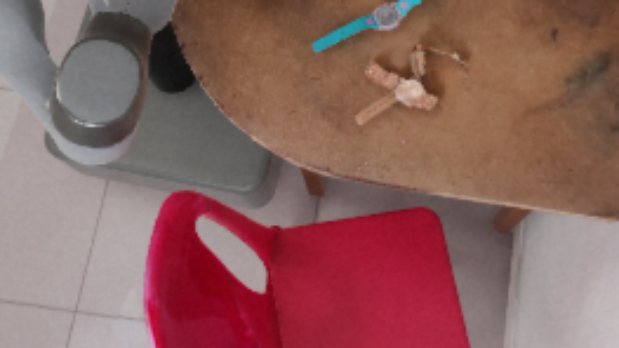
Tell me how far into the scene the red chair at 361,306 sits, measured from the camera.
149.7 centimeters
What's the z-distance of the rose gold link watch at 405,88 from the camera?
101.8 centimeters
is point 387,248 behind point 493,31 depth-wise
Yes
